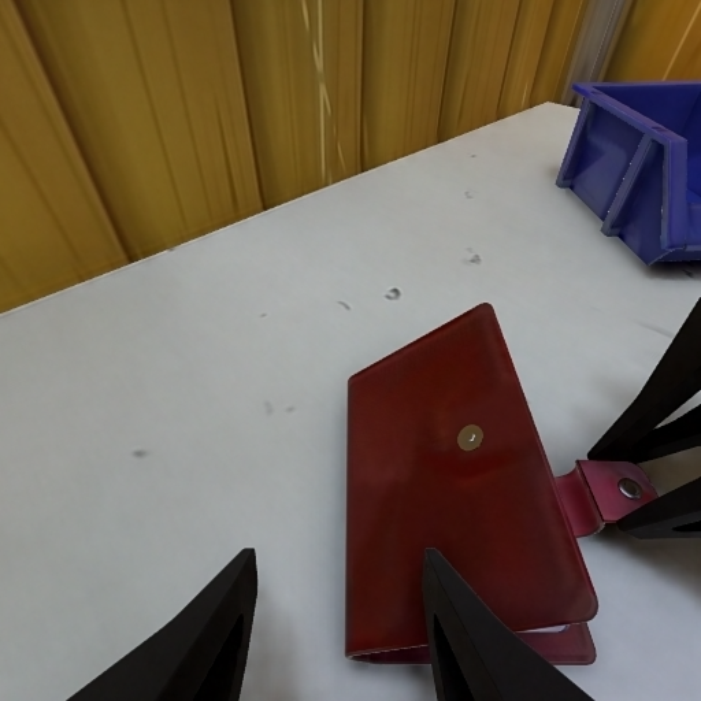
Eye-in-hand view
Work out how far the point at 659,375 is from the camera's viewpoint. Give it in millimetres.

around 145 mm

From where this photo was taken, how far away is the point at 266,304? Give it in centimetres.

around 26.9 cm

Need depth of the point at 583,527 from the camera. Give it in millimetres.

around 163 mm

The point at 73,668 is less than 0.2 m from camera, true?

yes

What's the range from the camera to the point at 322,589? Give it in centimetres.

around 15.2 cm

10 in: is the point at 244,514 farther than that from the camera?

no

